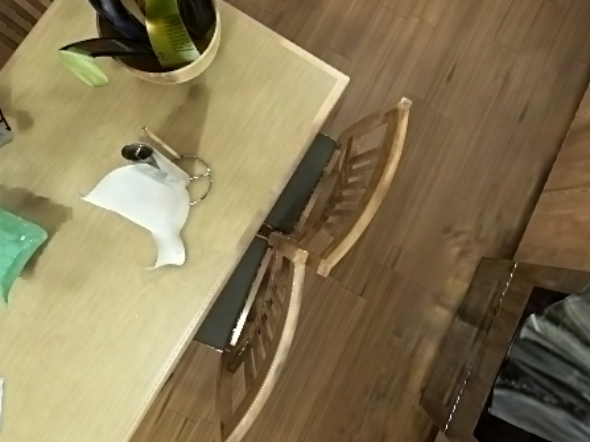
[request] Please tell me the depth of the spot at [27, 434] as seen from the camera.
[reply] 81 centimeters
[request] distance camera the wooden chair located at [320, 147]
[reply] 118 centimeters
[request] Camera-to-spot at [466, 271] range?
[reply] 165 centimeters
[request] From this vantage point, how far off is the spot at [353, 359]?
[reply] 161 centimeters
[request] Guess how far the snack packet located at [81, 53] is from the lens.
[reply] 62 centimeters
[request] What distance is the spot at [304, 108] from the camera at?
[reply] 85 centimeters
